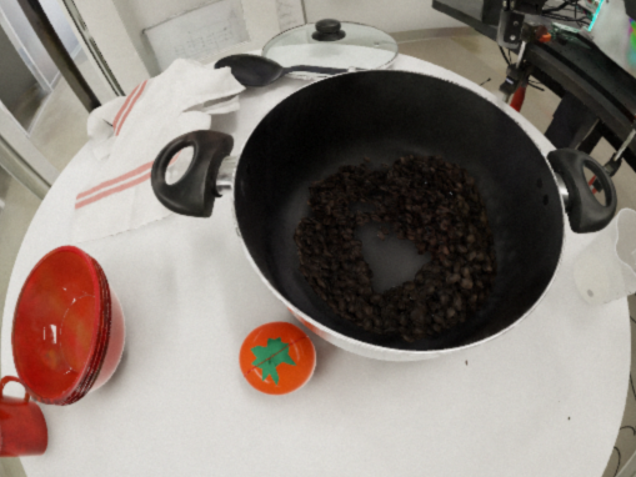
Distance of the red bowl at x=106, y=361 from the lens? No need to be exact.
Approx. 20 cm
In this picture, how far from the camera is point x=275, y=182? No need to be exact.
Approx. 28 cm
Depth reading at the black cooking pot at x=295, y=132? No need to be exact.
Approx. 27 cm
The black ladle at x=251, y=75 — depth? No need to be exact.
Approx. 42 cm
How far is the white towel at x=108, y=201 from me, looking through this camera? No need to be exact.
Approx. 33 cm
